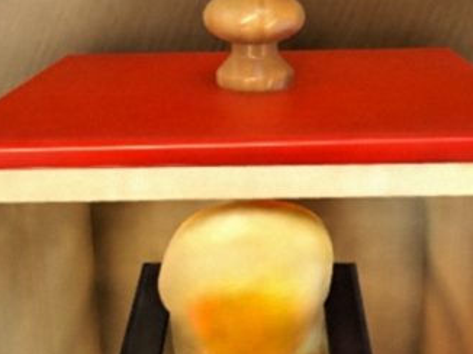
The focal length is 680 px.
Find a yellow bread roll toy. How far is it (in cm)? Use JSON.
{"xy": [225, 347], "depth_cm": 11.6}
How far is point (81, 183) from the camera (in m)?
0.119
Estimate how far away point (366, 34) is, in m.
0.212
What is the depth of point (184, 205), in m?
0.208
